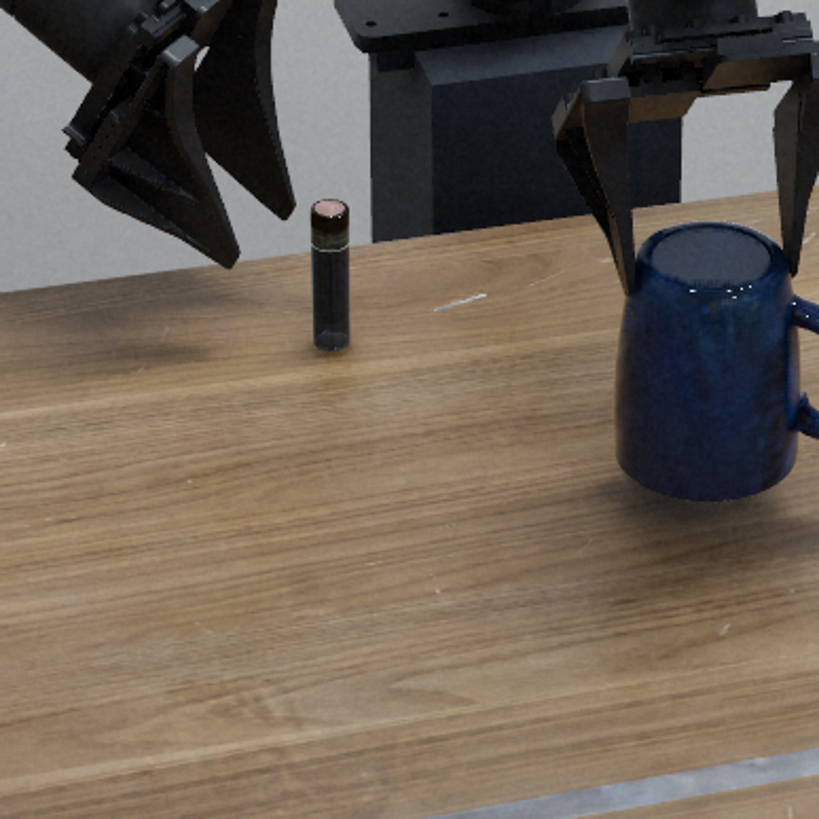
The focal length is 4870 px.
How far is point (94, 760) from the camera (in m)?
2.069
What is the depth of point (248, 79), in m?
2.342
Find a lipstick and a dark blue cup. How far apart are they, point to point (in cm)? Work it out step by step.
Lipstick: pixel (333, 229), depth ≈ 231.4 cm
Dark blue cup: pixel (693, 379), depth ≈ 216.5 cm
Offset across the image ≈ 18.3 cm
Depth offset = 231.4 - 216.5 = 14.9 cm
Total distance = sqrt(offset across the image^2 + depth offset^2) = sqrt(18.3^2 + 14.9^2) = 23.6 cm
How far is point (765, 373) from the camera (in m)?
2.172
